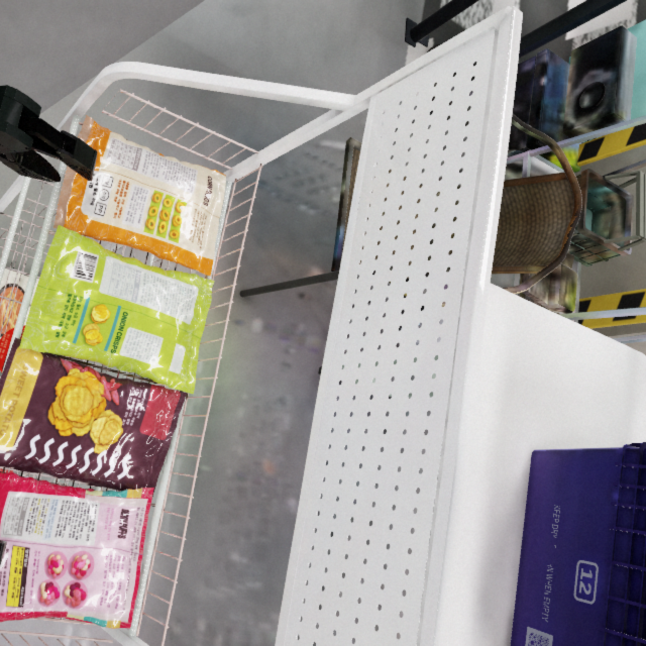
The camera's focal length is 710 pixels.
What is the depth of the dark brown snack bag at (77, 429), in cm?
89.2
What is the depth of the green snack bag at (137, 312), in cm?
98.7
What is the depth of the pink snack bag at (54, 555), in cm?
83.8
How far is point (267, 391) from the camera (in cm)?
209.7
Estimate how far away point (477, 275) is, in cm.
58.9
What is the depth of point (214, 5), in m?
2.155
